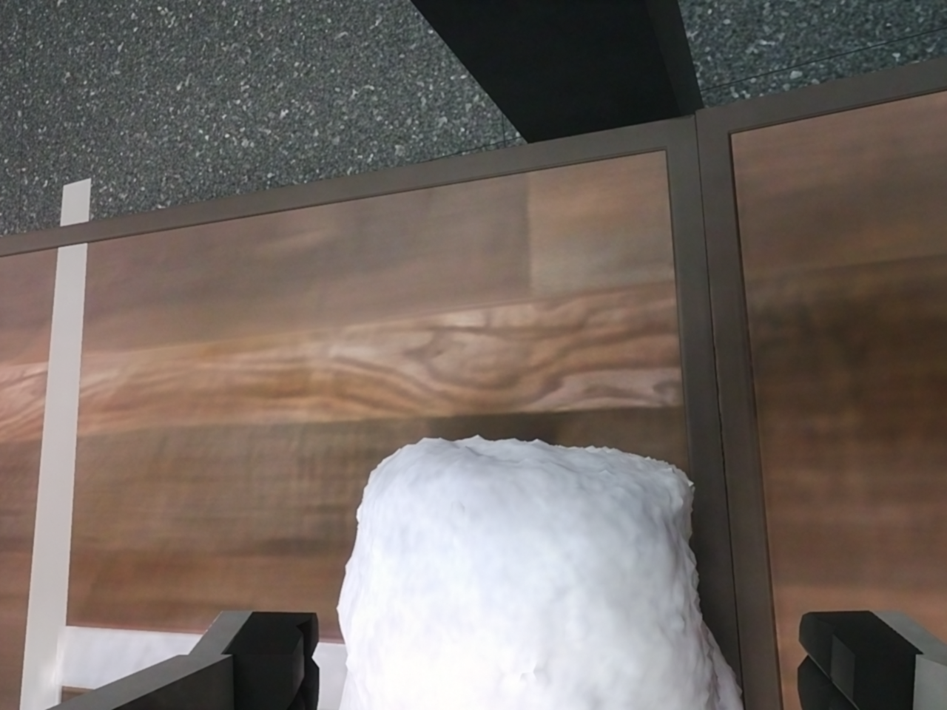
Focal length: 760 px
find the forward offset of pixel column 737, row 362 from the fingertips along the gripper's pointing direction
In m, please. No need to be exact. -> Close to 0.13 m.
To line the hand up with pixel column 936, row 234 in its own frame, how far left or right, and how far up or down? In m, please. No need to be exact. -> Shift 0.13 m to the right and 0.08 m up.
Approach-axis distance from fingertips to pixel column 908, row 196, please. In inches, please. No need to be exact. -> 5 in or so.
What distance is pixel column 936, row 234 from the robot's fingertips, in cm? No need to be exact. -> I estimate 19 cm.
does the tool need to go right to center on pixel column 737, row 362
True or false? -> true
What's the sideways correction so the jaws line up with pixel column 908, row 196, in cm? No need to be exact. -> 12 cm to the right or so.
